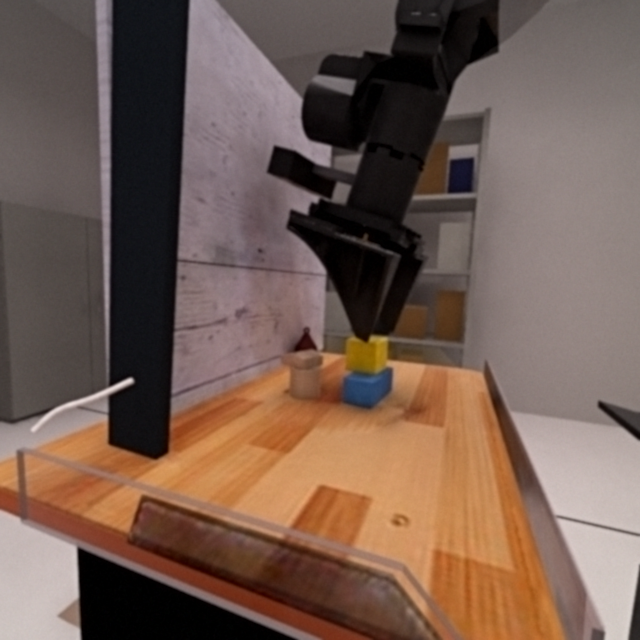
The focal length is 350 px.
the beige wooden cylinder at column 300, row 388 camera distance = 33.1 cm
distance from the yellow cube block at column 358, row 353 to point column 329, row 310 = 200.0 cm
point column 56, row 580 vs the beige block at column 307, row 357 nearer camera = the beige block at column 307, row 357
